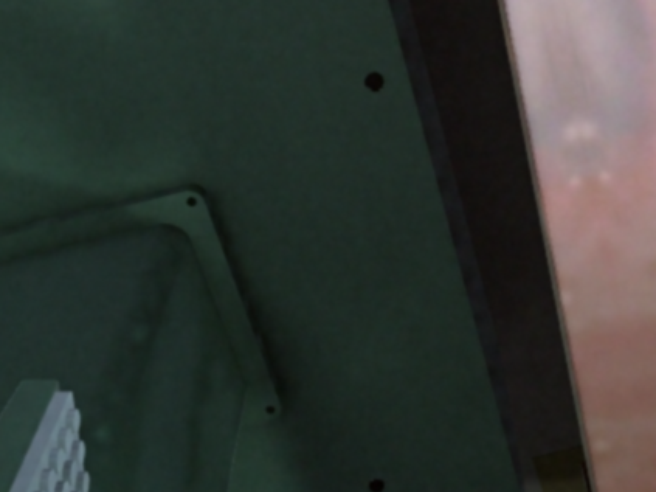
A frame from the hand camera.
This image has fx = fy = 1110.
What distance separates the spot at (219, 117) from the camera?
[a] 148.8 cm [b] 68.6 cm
[b] 68.6 cm
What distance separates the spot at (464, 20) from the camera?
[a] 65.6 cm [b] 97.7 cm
[b] 97.7 cm
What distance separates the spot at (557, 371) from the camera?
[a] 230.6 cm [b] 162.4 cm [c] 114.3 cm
[c] 114.3 cm
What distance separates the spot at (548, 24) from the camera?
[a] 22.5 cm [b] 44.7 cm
[a] 22.5 cm
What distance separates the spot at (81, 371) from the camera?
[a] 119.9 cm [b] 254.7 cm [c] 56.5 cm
[c] 56.5 cm
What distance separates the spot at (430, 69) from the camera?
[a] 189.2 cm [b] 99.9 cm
[b] 99.9 cm
